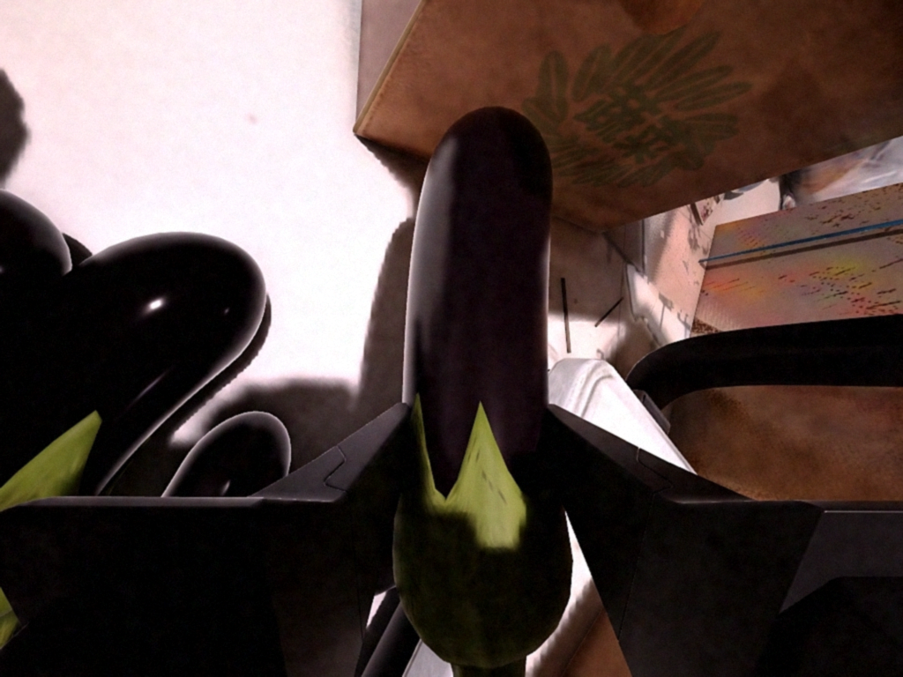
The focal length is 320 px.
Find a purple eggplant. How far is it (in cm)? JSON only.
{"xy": [466, 564], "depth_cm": 7.3}
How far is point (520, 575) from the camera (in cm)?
7.3
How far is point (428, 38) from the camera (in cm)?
15.2
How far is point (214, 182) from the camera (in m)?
0.18
